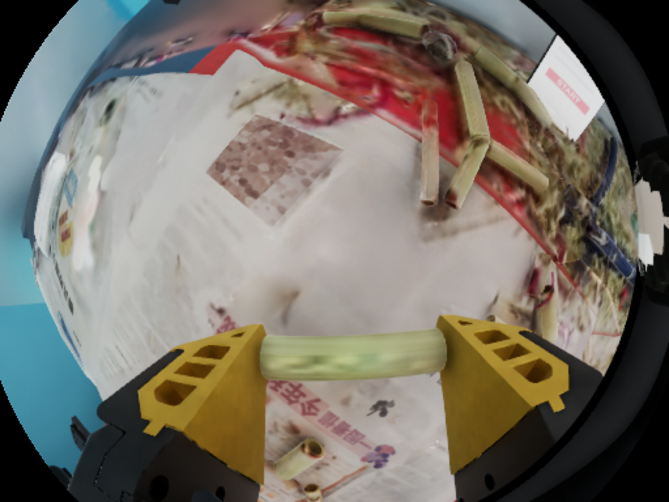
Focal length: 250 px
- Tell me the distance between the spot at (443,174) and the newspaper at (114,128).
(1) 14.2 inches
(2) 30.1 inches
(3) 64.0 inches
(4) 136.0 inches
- 1
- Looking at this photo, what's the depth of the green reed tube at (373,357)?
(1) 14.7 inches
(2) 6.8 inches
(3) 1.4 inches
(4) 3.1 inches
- 4
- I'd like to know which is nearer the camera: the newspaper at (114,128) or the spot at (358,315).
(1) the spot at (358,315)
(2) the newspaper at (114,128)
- 1
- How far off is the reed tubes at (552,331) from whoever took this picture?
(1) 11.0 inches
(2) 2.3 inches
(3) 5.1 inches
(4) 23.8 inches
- 3
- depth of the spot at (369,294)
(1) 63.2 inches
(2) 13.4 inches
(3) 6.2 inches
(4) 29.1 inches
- 3
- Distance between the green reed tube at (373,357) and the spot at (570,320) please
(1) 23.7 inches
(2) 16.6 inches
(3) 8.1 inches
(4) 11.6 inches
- 3
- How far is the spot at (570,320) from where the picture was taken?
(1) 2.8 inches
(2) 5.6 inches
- 2
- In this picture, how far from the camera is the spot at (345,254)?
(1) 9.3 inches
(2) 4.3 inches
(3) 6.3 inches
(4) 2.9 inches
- 3
